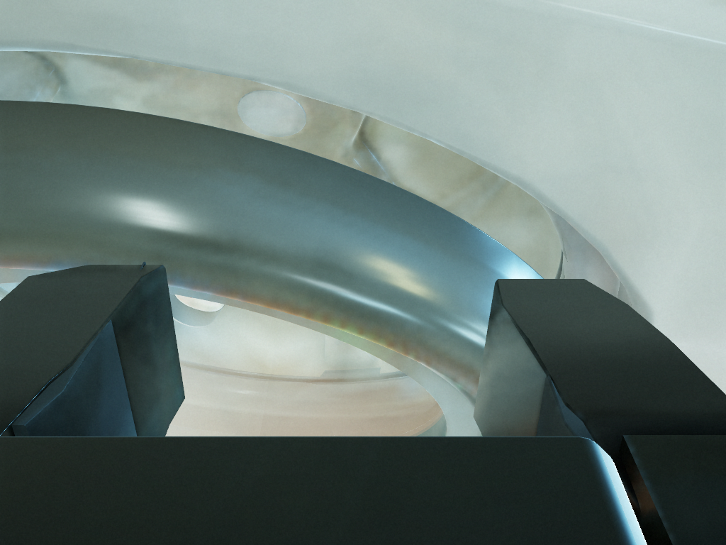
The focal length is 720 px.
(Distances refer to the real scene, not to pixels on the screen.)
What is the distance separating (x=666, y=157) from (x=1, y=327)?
111mm

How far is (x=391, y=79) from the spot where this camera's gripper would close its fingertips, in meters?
0.046

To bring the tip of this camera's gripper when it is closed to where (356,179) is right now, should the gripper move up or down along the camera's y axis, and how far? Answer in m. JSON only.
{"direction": "up", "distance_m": 0.025}

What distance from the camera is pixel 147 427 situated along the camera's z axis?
0.091 metres

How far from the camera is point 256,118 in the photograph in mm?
303

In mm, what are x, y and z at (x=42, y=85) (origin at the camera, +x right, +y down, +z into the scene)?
(-125, -73, 283)

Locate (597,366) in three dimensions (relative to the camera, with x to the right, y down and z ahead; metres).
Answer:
(0.024, 0.010, 0.075)

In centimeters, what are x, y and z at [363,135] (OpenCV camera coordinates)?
(0.0, -6.2, 32.9)

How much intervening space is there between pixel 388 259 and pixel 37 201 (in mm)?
63

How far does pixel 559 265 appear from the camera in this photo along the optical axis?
0.247 meters

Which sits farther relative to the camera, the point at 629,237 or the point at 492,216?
the point at 492,216

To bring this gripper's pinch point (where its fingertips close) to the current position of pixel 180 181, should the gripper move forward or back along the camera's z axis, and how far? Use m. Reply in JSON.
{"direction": "forward", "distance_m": 0.026}

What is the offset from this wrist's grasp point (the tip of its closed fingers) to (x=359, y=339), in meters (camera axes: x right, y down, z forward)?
(0.004, 0.008, 0.069)

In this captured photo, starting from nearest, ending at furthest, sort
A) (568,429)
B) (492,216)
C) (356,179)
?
(568,429) < (356,179) < (492,216)

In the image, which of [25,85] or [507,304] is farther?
[25,85]

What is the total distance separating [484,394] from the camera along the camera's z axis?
0.321 ft

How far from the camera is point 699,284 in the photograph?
0.168 meters

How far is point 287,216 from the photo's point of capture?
0.131 meters

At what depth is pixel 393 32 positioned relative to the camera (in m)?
0.113

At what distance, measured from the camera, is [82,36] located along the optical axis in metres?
0.120

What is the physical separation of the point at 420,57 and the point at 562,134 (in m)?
0.031

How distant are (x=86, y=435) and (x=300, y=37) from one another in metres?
0.071

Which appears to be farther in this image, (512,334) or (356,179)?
(356,179)

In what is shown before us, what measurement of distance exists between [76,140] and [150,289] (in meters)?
0.051

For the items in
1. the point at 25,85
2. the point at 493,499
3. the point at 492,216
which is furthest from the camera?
the point at 492,216

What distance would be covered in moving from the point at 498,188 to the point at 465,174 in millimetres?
18

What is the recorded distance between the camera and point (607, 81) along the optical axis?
0.117m
